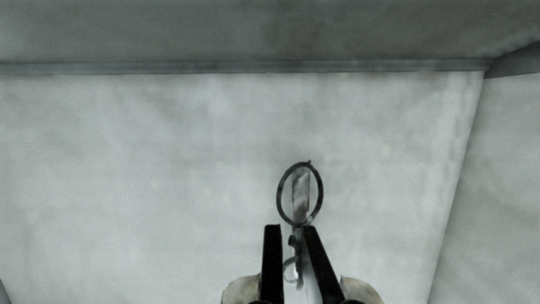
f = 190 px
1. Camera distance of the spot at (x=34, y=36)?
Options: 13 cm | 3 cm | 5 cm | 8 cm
8 cm
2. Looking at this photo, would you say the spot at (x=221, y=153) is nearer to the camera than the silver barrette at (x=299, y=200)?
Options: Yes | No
No
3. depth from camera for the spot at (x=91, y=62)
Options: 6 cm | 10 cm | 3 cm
10 cm
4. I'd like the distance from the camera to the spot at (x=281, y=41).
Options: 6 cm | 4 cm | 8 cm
8 cm
